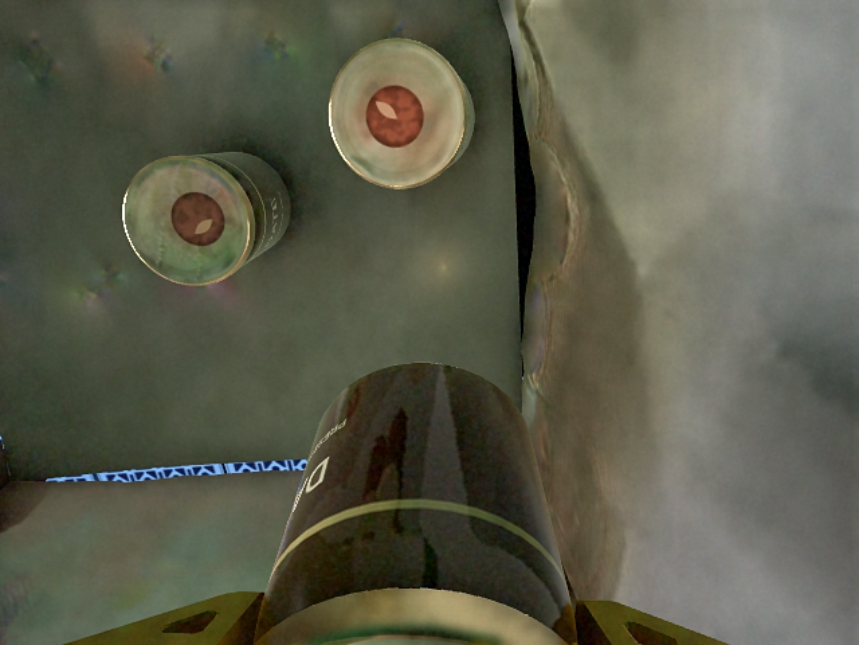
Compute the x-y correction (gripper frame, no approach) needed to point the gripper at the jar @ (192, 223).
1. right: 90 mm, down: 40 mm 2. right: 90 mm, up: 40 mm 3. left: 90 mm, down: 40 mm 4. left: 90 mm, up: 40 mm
4
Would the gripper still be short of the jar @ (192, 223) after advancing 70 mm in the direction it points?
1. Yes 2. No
1
